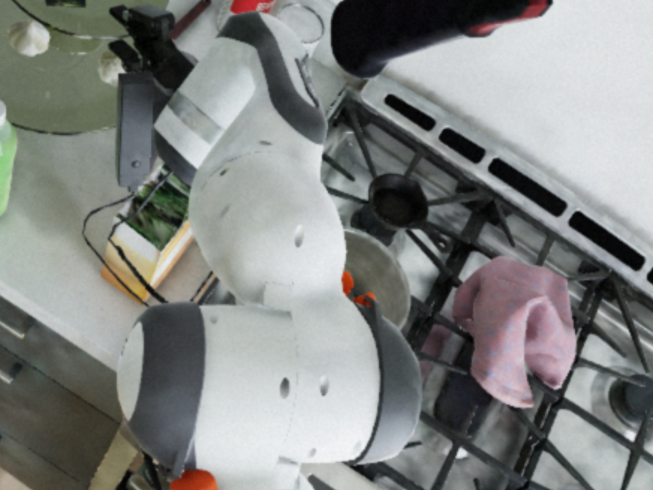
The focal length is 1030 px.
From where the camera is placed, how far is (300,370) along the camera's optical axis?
0.688 metres

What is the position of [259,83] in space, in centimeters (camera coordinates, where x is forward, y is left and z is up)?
(90.4, 5.9, 14.2)

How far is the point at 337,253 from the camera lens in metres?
0.737

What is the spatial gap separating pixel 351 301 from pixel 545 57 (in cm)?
85.0

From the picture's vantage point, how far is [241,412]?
2.215 ft

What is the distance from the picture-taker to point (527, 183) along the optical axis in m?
1.591

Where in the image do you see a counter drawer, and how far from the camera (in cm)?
[53, 427], 158.5 cm

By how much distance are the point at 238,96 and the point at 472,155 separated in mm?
667

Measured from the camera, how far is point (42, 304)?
50.45 inches

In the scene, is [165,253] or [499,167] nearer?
[165,253]

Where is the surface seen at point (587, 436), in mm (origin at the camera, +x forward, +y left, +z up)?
(1518, -387, -284)

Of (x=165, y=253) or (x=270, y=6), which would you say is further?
(x=270, y=6)

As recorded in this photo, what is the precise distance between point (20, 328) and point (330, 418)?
751mm

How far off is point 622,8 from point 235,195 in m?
0.827

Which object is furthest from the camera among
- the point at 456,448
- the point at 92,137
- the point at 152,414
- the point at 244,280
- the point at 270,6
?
the point at 270,6

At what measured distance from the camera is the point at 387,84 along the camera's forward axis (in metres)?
1.597

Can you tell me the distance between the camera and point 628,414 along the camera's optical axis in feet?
5.009

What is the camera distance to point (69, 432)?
156.8cm

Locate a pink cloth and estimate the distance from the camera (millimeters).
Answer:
(538, 319), 1432 millimeters
